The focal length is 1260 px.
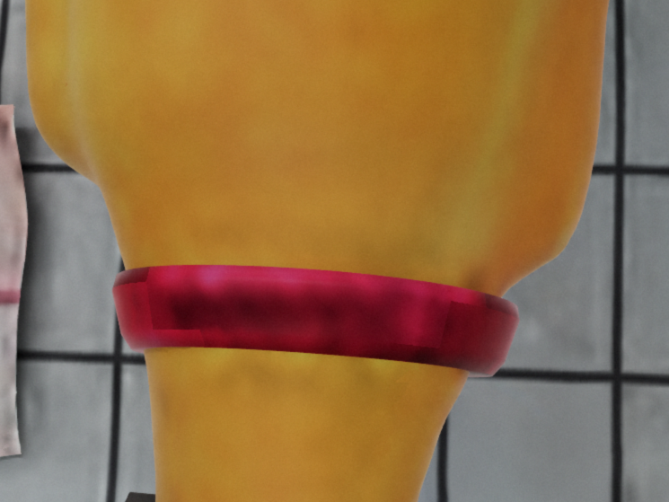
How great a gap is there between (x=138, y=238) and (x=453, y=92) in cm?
3.6

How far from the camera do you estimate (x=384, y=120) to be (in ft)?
0.398

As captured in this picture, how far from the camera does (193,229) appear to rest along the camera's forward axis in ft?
0.410

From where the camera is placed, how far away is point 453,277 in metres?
0.130

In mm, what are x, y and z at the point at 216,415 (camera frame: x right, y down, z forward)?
(-12, 17, 126)

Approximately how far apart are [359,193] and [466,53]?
0.017m

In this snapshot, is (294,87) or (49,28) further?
(49,28)

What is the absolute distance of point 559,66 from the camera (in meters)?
0.139

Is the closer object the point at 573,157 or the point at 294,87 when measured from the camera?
the point at 294,87

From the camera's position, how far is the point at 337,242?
0.403ft

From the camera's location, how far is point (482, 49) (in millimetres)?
126

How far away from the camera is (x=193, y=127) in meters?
0.122

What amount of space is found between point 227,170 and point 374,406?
0.028m

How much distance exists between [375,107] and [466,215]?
0.66 inches

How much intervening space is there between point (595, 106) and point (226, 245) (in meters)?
0.050

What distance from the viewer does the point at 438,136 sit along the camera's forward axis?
0.124 m

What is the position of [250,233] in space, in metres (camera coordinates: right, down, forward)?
(-0.008, -0.002, 0.123)

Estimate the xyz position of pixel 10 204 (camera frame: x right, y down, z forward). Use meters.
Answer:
(-0.076, -0.011, 0.292)

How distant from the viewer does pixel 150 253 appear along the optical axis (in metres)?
0.130
